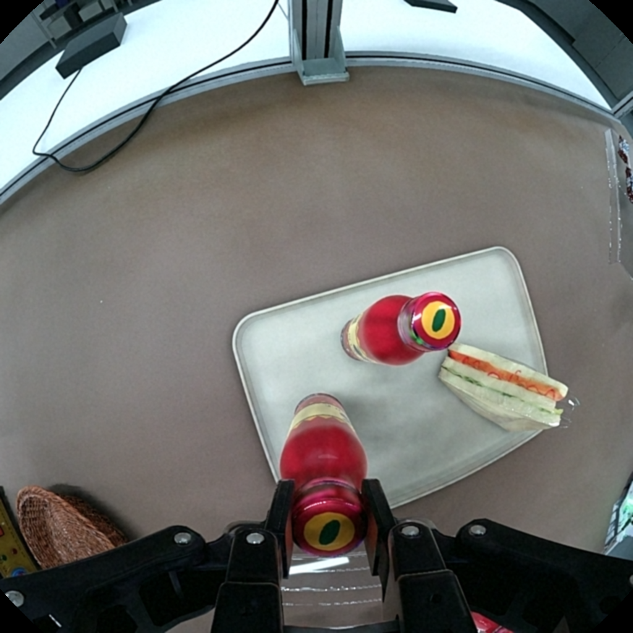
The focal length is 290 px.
The z-distance from the camera to the brown wicker basket located at <65, 507> is 8 inches.
Between the sandwich located at <514, 400> and the point at <483, 544>, the one lying at greater depth is the sandwich located at <514, 400>.
From the brown wicker basket located at <65, 507> to the sandwich located at <514, 400> it is 22 inches.
Seen from the camera, the point at <523, 509> lies at a depth of 11 inches.
Between the point at <572, 301> and the point at <378, 546>, the one that comes first in depth is the point at <378, 546>.
The point at <475, 450> and the point at <583, 369> are 10 inches apart.
From the lens, the point at <475, 450> is about 12 inches away.
